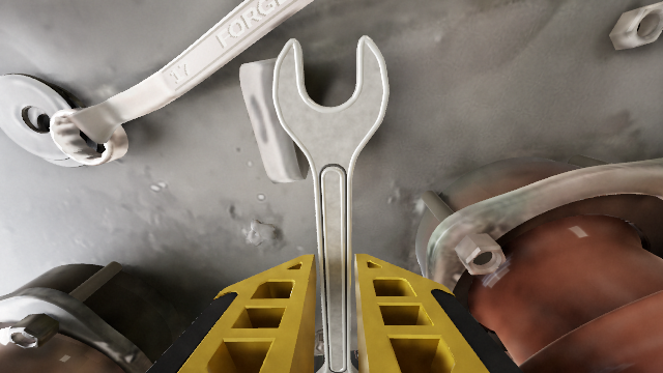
Q: how much further does the gripper need to advance to be level with the steel nut at <644, 16>
Tell me briefly.
A: 2.2 in or so.
Q: lateral offset of the silver ring spanner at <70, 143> from the end effector's fingertips. Tell me briefly.
A: I'd say 5.3 in to the left.
Q: The washer at <32, 116>, left of the hand or right of it? Tell me briefly.
A: Left.
Q: What is the projected distance from the fingertips to the washer at <32, 116> along the approach direction? Tell me briefly.
A: Roughly 1.9 in ahead of the tips.
Q: The steel nut at <644, 16>, left or right of the fingertips, and how much? Tell me briefly.
A: Around 5.2 in to the right.
